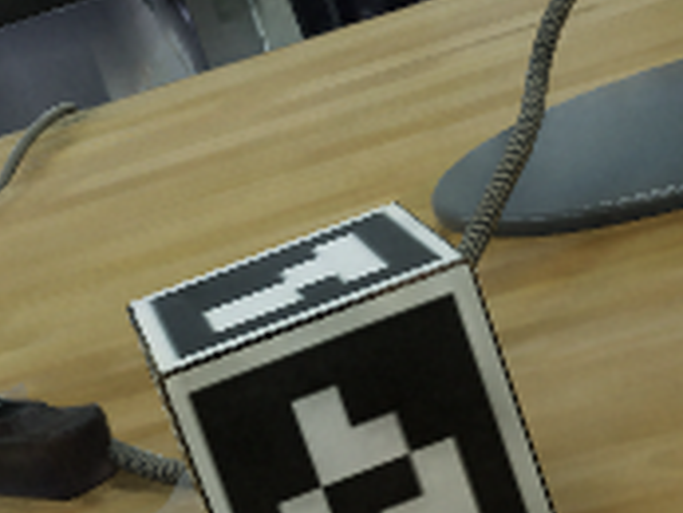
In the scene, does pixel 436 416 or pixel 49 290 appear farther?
pixel 49 290

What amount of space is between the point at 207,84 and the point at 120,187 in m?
0.182

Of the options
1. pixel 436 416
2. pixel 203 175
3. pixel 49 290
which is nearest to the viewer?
pixel 436 416

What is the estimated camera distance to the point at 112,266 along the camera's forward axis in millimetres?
704

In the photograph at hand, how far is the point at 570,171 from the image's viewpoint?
59.0 centimetres

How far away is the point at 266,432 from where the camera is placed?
356 mm

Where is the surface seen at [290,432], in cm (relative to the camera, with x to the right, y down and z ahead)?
(-0.9, 3.0, 35.7)

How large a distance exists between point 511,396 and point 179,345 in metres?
0.057

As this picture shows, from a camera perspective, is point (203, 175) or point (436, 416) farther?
point (203, 175)

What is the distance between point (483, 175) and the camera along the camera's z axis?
0.621 m

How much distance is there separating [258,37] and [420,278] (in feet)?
3.820

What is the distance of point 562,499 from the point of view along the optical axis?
39.4cm

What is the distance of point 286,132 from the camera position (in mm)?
825

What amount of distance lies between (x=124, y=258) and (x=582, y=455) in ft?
1.059

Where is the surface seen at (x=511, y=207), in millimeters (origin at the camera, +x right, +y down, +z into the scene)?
(46, -13, 579)

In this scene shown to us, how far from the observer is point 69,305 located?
2.201 ft

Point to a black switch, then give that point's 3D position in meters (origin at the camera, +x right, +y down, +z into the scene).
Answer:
(49,455), at (-0.067, 0.046, 0.481)

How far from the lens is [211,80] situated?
101.1 cm
